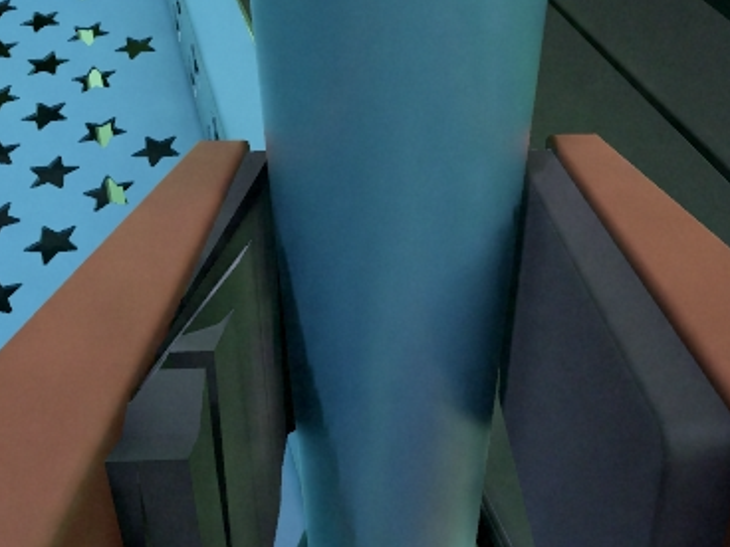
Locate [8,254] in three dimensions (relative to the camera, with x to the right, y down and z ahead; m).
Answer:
(-0.079, -0.005, 0.169)

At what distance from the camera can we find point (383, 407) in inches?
2.29

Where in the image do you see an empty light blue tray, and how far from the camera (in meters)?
(189, 12), 0.167 meters

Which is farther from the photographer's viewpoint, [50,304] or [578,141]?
[578,141]

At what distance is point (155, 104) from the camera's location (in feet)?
0.658

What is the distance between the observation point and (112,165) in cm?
18.6

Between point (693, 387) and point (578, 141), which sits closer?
point (693, 387)

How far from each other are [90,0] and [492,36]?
0.226 metres

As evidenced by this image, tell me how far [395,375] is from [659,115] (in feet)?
0.722

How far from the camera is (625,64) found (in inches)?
10.33

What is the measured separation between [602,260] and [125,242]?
27 mm

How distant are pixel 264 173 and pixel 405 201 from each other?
0.046 ft

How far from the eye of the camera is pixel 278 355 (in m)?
0.062

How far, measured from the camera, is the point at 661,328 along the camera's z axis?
0.036 meters

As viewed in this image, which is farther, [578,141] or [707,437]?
[578,141]

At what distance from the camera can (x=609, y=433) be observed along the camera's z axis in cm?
3.6

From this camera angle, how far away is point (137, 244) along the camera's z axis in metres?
0.044

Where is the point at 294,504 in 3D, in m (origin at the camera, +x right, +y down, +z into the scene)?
(-0.012, 0.039, 0.132)
